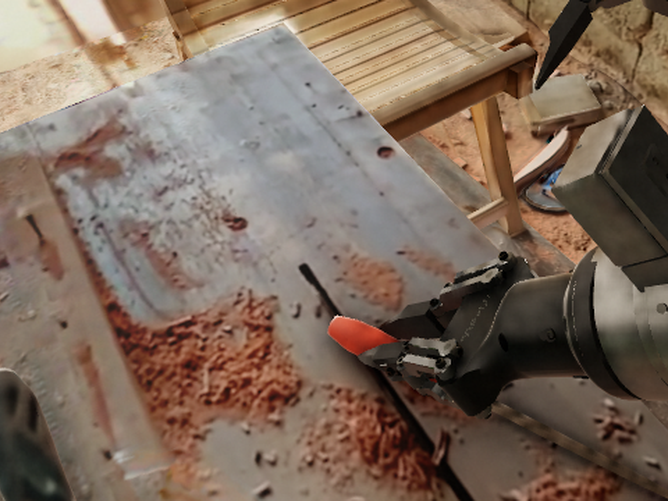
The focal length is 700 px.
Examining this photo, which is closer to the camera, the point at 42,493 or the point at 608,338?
the point at 608,338

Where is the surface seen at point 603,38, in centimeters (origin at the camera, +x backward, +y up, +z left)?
(-190.9, 58.2, -73.9)

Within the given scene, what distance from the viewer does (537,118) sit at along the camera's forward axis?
1826 millimetres

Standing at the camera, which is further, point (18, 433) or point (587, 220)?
point (18, 433)

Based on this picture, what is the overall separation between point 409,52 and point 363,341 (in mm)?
1058

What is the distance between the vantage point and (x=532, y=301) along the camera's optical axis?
0.33 m

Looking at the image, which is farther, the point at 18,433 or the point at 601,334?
the point at 18,433

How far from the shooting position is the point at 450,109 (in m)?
1.25

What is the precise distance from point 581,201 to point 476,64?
108.8 cm

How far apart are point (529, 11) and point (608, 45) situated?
339 millimetres

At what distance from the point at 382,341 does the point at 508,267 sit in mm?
106

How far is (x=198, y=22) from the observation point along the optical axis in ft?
4.82

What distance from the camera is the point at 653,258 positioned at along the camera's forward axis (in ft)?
0.81

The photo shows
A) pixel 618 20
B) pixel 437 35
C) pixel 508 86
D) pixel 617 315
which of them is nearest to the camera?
pixel 617 315

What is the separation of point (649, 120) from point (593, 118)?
173.7 cm

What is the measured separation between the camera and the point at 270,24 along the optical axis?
1479mm

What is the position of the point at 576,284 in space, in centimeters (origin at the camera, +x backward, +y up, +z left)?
(-29.3, -1.4, -10.2)

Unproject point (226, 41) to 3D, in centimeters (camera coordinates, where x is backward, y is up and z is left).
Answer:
(-145.1, 42.9, 22.0)

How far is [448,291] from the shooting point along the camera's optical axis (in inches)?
15.83

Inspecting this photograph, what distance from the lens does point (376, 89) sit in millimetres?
1314

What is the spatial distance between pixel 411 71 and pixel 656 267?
114.9 cm

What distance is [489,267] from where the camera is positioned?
0.39m

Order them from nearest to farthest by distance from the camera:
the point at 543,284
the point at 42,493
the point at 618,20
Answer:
1. the point at 543,284
2. the point at 42,493
3. the point at 618,20
